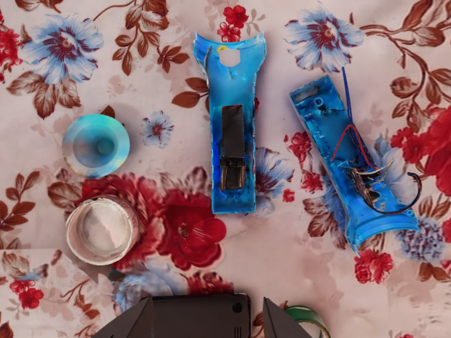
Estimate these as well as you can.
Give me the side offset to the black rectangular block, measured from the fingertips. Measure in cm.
Right 1.0 centimeters.
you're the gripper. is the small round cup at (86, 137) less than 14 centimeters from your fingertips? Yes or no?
No.
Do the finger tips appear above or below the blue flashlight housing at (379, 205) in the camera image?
Below.
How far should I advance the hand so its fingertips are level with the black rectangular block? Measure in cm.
11.9 centimeters.
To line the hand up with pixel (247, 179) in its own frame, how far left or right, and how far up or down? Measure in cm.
Right 2.5 centimeters, then down 1.4 centimeters.
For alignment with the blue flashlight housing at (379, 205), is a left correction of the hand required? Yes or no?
No.
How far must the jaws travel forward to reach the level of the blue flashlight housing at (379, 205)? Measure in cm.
12.3 centimeters.
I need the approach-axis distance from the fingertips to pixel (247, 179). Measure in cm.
13.6 centimeters.
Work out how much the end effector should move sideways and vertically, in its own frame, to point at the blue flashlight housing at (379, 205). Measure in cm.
Right 14.7 centimeters, then down 3.4 centimeters.
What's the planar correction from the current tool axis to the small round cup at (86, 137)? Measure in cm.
Left 11.7 centimeters, then up 2.7 centimeters.
